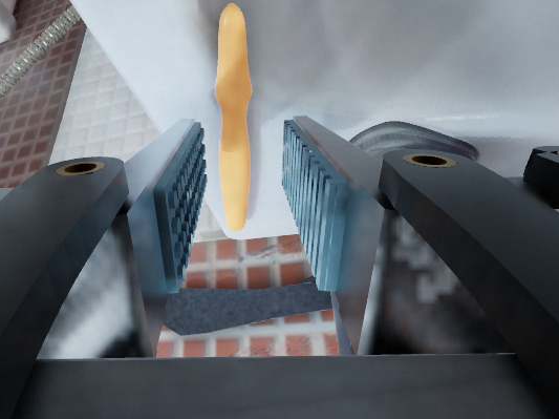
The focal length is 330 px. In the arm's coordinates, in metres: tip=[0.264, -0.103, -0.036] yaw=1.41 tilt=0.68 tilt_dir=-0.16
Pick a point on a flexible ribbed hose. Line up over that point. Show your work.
Flexible ribbed hose: pixel (12, 72)
Spot straight below the gripper: (243, 124)
Error right in the image ≈ -0.230 m
Error up in the image ≈ -0.143 m, ignoring height (the point only appears above the landing spot because of the viewpoint)
Image right, in the arm's axes = (cos(yaw), sin(yaw)) = (cos(1.41), sin(1.41)) = (0.160, 0.987)
Image up, in the arm's axes = (-sin(yaw), cos(yaw)) = (-0.987, 0.160)
Move = error right * image right + error up * image up = -0.230 * (0.160, 0.987) + (-0.143) * (-0.987, 0.160) = (0.104, -0.250) m
Target = tip + move = (0.264, -0.103) + (0.104, -0.250) = (0.368, -0.353) m
Length of the move = sqrt(0.104^2 + (-0.250)^2) = 0.271 m
Lined up already (within 0.02 m)? 0.271 >= 0.02, so no
